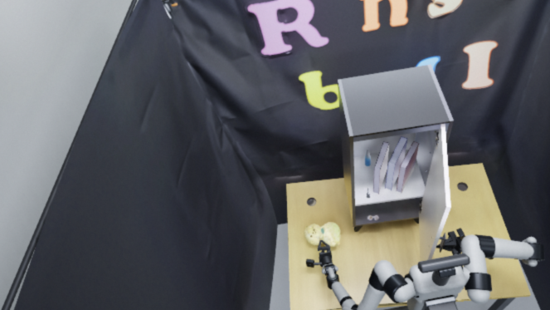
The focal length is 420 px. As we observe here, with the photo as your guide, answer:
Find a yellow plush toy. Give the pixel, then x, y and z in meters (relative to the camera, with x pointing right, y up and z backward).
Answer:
(315, 233), at (0.228, -0.436, -2.325)

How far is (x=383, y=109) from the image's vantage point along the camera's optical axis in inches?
65.75

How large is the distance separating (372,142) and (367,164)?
12.8 cm

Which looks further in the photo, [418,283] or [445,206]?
[418,283]

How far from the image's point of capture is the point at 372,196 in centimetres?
213.3

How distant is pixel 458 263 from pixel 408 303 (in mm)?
499

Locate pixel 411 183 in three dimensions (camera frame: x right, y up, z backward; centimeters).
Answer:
(70.8, -14.6, -213.8)

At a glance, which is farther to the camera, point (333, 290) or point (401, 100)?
point (333, 290)

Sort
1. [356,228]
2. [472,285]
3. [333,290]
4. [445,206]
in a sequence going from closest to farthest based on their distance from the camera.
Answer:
[445,206], [472,285], [333,290], [356,228]

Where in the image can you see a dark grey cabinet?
[362, 113]

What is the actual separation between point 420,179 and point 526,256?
24.80 inches

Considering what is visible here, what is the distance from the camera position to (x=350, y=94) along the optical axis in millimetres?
1745

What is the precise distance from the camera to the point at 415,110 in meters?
1.641

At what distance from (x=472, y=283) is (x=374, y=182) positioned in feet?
2.162

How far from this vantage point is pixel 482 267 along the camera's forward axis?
5.195 feet

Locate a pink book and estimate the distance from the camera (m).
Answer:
(410, 161), 1.955 m

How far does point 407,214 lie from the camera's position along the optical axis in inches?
88.91

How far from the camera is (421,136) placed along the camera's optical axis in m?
2.051

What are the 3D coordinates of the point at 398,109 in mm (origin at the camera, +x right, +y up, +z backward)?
(495, 182, -1657)

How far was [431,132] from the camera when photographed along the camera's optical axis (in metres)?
1.851
